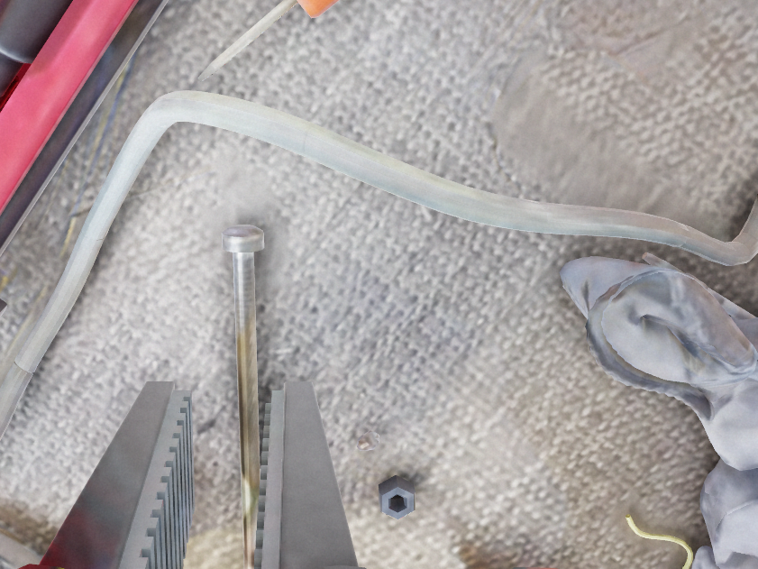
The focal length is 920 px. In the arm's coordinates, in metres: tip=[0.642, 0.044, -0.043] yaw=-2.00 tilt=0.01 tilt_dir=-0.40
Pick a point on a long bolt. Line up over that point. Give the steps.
Long bolt: at (248, 379)
Going straight down, the gripper lands at: (235, 410)
Offset right in the image ≈ 0.003 m
Offset up in the image ≈ 0.008 m
Image right, in the arm's axes = (cos(yaw), sin(yaw)) = (cos(-2.00), sin(-2.00)) = (-0.416, -0.909)
Image up, in the arm's axes = (-sin(yaw), cos(yaw)) = (0.909, -0.416)
Move = offset right × image right + offset up × image up = 0.003 × (-0.416, -0.909) + 0.008 × (0.909, -0.416) = (0.006, -0.006) m
Goal = tip + move = (0.642, 0.044) + (0.006, -0.006) = (0.648, 0.038) m
Length of the move = √(0.006² + (-0.006)²) = 0.008 m
Already lined up (within 0.02 m)? 0.008 < 0.02, so yes
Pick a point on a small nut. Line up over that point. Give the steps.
Small nut: at (399, 487)
Going straight down, the gripper lands at: (235, 410)
Offset right in the image ≈ 0.030 m
Offset up in the image ≈ -0.014 m
Image right, in the arm's axes = (cos(yaw), sin(yaw)) = (cos(-2.00), sin(-2.00)) = (-0.416, -0.909)
Image up, in the arm's axes = (-sin(yaw), cos(yaw)) = (0.909, -0.416)
Move = offset right × image right + offset up × image up = 0.030 × (-0.416, -0.909) + (-0.014) × (0.909, -0.416) = (-0.025, -0.021) m
Goal = tip + move = (0.642, 0.044) + (-0.025, -0.021) = (0.617, 0.023) m
Length of the move = √((-0.025)² + (-0.021)²) = 0.033 m
Already lined up (within 0.02 m)? 0.033 ≥ 0.02, so no
